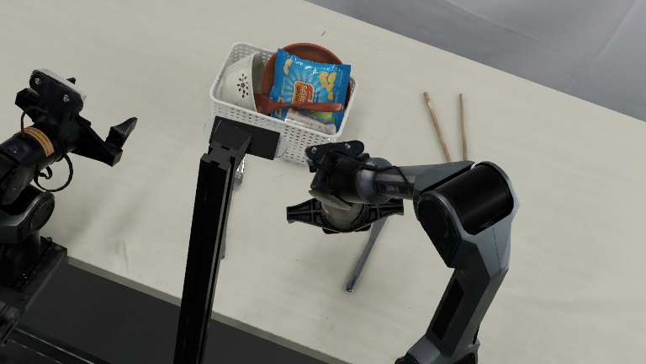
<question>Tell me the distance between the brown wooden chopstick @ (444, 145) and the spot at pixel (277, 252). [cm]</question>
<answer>37 cm.</answer>
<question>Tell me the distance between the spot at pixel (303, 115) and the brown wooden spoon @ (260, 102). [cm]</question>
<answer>10 cm.</answer>
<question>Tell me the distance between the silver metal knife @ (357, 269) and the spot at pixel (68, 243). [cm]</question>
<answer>43 cm.</answer>
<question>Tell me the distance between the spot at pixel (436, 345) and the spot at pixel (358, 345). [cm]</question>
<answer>26 cm.</answer>
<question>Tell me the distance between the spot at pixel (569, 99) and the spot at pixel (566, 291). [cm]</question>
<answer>43 cm.</answer>
